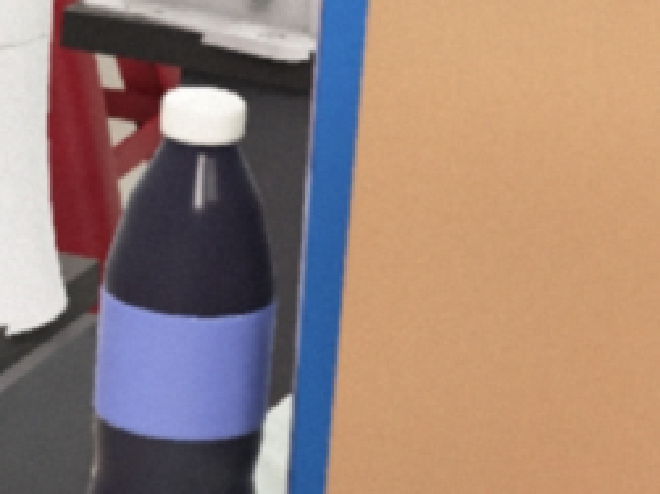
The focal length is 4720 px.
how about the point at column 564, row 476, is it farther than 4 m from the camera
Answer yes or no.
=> no
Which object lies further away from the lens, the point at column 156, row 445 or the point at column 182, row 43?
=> point at column 182, row 43
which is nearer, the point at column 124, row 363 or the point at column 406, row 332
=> point at column 406, row 332
